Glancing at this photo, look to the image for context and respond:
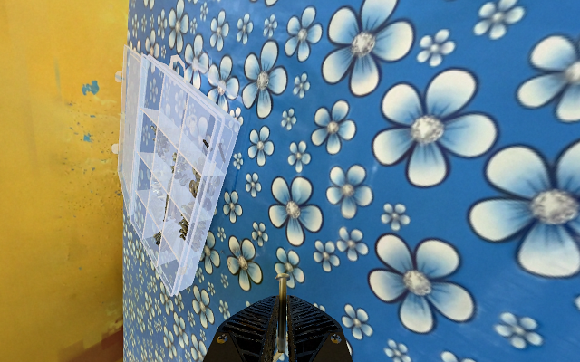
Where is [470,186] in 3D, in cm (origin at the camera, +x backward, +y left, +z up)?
(-10.2, -9.5, -0.3)

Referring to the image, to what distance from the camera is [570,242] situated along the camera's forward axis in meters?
0.085

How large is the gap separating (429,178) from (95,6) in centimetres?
84.1

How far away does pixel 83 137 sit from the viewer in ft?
1.760

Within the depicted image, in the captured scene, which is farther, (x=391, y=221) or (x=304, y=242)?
(x=304, y=242)

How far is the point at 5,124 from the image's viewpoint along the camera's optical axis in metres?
0.436

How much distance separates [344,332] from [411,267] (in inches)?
3.15

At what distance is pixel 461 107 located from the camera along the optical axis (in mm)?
101

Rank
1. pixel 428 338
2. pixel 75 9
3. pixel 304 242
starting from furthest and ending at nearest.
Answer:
pixel 75 9 > pixel 304 242 > pixel 428 338

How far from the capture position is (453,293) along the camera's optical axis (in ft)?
0.362

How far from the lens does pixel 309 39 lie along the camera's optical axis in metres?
0.149

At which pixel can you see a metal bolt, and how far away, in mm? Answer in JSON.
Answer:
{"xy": [283, 317], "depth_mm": 133}

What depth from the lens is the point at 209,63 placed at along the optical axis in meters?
0.226

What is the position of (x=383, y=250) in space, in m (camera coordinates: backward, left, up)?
(-0.130, -0.063, -0.047)

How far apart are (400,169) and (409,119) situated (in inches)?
1.18

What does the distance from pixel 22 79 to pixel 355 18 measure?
2.415ft

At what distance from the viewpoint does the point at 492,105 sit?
9.5cm

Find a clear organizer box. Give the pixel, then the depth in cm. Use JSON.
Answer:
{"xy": [181, 120], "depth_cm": 27.2}

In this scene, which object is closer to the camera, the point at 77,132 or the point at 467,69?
the point at 467,69
